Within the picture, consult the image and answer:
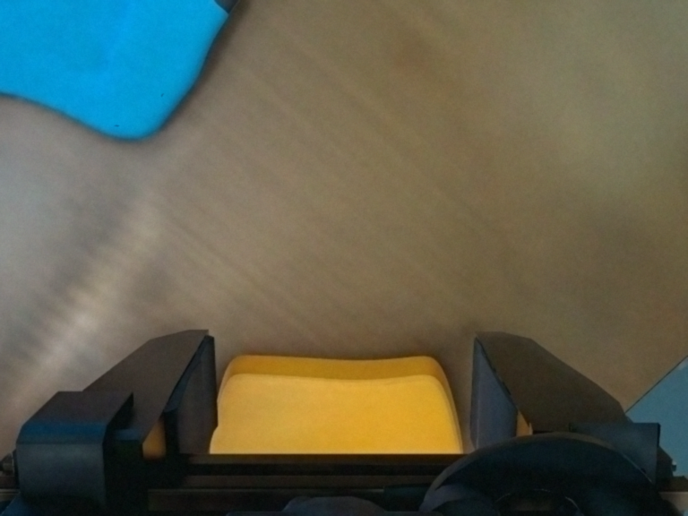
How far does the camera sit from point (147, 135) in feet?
0.453

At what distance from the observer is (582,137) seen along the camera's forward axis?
0.141 metres

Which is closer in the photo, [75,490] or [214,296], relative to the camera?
[75,490]

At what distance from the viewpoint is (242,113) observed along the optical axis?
14.1cm

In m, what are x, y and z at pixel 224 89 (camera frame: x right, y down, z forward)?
(-0.024, -0.034, 0.140)

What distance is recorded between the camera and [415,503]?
0.315ft

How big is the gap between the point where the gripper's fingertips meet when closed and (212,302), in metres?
0.033

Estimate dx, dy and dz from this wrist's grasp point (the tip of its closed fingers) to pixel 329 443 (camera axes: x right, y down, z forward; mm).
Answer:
(-2, 15, 3)

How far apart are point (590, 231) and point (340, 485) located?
0.082m

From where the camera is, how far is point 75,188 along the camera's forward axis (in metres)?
0.145

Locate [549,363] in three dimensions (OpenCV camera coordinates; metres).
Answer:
(0.037, 0.019, 0.122)

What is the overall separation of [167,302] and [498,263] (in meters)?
0.072

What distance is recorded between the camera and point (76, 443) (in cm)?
9.1

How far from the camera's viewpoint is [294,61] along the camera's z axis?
13.8cm

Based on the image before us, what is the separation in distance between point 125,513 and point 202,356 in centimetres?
3.7

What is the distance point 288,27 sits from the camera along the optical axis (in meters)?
0.137

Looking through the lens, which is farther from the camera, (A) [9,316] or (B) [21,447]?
(A) [9,316]

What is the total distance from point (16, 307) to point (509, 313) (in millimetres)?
108

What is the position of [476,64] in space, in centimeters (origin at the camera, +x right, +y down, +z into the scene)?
(2.7, -3.9, 13.8)

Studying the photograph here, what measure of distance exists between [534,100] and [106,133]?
0.088m

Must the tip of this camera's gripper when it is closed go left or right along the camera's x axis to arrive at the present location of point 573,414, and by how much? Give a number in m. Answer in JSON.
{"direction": "right", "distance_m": 0.035}

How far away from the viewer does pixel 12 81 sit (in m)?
0.137

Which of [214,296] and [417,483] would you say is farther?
[214,296]

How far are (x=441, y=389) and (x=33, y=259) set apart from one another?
9.2cm
